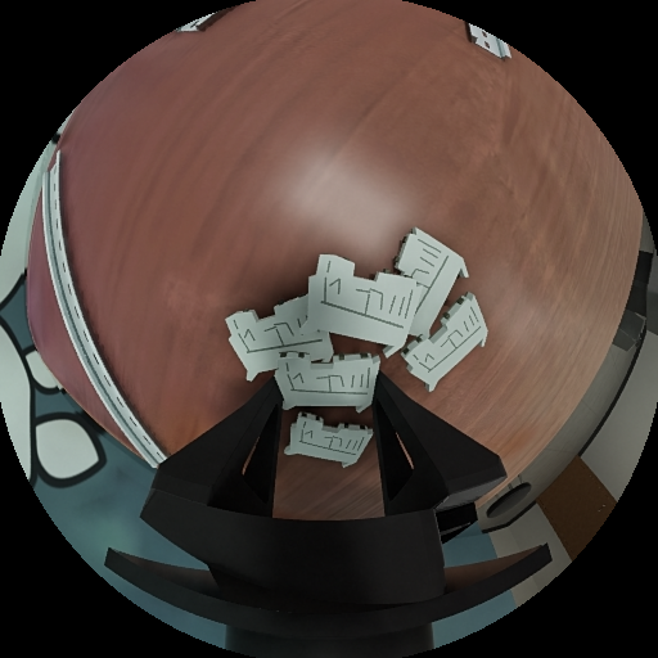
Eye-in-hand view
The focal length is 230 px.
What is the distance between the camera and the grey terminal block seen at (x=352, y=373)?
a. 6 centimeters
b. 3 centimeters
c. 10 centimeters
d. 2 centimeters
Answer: c
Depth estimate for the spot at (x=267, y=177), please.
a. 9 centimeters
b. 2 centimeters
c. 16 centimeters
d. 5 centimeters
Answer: a
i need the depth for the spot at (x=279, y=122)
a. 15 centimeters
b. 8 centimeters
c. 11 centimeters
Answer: b
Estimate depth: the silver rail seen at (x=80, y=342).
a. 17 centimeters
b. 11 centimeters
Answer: b
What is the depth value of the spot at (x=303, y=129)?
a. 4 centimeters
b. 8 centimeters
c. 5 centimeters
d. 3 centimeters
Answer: b
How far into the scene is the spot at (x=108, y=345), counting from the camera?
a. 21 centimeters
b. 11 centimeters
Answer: b
